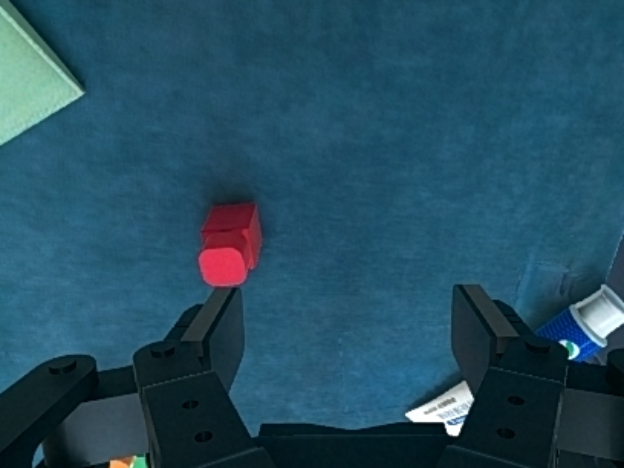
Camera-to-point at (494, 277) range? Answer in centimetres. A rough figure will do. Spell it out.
thirty-nine centimetres
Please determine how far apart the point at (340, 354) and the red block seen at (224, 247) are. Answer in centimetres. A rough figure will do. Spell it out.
seventeen centimetres
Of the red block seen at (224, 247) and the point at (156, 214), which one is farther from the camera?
the point at (156, 214)
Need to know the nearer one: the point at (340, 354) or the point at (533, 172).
the point at (533, 172)
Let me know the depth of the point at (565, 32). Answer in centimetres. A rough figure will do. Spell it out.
thirty-one centimetres
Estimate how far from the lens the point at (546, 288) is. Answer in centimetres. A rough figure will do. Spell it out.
forty centimetres
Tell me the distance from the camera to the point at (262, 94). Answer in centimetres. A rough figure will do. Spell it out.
thirty-three centimetres
